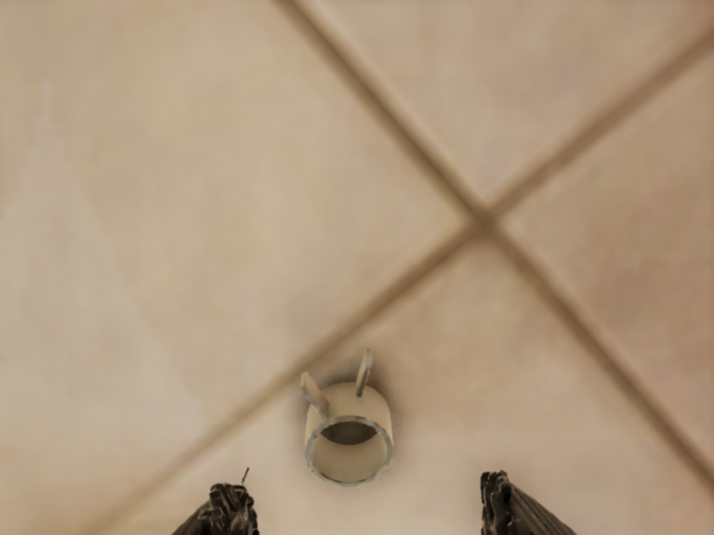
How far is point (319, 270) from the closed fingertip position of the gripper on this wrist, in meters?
0.04

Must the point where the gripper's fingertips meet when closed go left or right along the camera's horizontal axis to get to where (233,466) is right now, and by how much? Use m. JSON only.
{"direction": "left", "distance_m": 0.024}

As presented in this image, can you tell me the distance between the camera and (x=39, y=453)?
11.4 centimetres

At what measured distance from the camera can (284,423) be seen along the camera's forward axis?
11.2 cm

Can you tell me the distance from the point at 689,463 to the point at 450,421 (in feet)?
0.15

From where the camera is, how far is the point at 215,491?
8.1cm

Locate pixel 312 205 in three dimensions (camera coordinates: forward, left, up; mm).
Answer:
(96, 7, 9)

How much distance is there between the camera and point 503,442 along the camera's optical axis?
11.4cm

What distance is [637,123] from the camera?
0.303ft

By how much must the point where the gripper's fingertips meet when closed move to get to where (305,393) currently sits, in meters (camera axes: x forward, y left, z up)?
(0.003, 0.009, 0.018)

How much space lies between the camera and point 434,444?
114mm

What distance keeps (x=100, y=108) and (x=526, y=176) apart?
6.3cm

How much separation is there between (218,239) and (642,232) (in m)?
0.07

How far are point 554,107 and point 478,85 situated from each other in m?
0.01

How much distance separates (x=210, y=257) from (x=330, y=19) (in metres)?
0.04

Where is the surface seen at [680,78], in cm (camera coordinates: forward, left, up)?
(9.0, -4.6, 2.7)

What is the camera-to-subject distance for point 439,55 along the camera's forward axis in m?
0.09

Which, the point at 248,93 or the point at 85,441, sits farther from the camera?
the point at 85,441

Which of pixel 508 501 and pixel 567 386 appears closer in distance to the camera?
pixel 508 501

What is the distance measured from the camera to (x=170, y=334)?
10.5cm

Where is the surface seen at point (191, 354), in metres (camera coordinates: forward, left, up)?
(0.106, 0.028, -0.015)

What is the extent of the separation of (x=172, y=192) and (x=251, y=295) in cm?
2.0

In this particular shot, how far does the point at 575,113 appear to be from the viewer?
9.2cm

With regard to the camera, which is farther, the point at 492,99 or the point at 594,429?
the point at 594,429
